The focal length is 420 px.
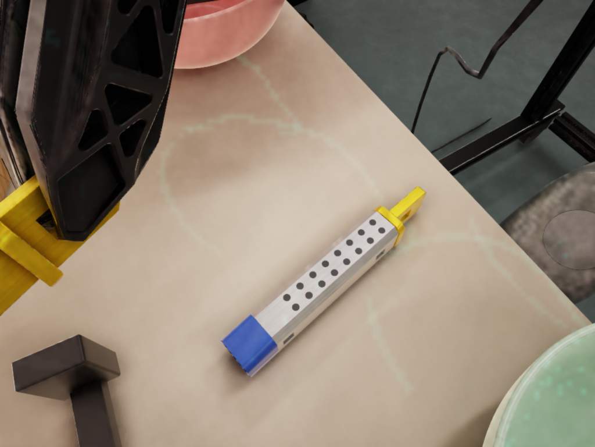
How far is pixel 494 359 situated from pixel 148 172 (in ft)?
0.643

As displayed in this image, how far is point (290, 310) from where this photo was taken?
175 mm

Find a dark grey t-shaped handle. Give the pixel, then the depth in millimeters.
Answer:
[50,369], 143 millimeters

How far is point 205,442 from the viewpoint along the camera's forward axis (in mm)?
172

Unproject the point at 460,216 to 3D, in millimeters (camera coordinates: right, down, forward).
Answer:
(84, -3, 217)

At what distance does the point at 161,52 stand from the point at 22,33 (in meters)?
0.028

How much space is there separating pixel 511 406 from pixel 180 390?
127mm

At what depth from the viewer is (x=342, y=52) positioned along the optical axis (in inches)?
54.61

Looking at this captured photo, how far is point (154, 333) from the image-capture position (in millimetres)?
193

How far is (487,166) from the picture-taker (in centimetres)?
116.5

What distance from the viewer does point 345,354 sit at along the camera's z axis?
18.6 centimetres

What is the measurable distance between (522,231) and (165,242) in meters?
0.306

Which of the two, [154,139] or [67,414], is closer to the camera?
[154,139]

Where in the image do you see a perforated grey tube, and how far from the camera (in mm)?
(361, 249), 187 mm

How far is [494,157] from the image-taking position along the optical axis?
1178mm

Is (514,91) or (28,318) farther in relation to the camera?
(514,91)

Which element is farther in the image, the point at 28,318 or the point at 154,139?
the point at 28,318

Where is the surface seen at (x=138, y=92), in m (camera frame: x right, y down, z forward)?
(-0.034, -0.028, 0.092)

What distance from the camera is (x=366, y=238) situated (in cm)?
19.0

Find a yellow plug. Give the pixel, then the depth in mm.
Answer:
(401, 211), 196 mm
